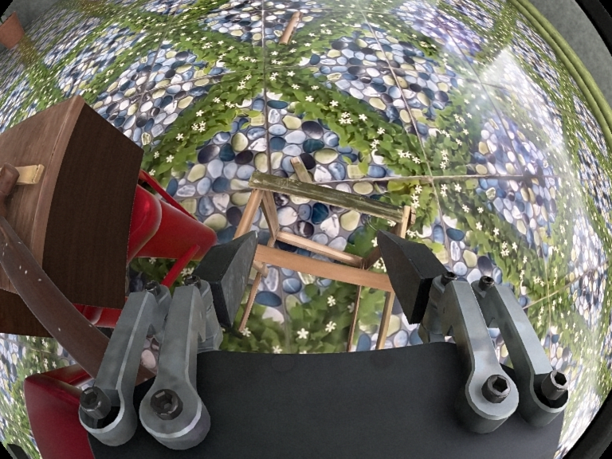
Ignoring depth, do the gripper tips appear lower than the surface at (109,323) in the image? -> no
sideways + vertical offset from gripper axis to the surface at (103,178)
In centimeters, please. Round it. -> left by 26 / up by 2
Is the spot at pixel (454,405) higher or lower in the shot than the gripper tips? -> lower
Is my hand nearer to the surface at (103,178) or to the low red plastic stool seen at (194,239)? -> surface at (103,178)
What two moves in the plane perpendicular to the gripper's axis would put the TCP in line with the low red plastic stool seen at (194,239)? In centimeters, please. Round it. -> left by 22 / down by 13
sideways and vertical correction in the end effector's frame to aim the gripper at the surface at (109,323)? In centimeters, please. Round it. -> left by 34 / down by 22
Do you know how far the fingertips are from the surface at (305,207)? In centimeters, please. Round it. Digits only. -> 43
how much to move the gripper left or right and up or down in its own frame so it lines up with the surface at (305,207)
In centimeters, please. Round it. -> left by 1 / down by 11
